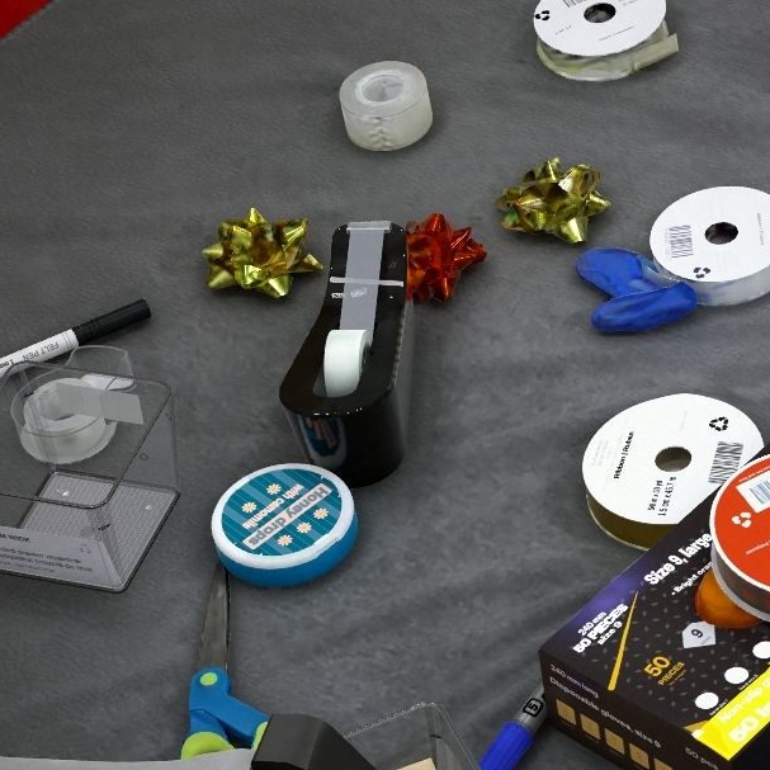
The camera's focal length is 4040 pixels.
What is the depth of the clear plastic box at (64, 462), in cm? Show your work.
Real size ≈ 11.9 cm
Edges: (44, 580), (81, 367)
Size in the image = √((81 − 44)² + (580 − 367)²) = 216 px
Depth = focal length × real size ÷ size in the image = 4040 × 11.9 ÷ 216 = 222.6 cm
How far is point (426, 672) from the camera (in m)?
2.126
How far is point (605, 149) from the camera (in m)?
2.421
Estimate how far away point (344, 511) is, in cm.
219.7
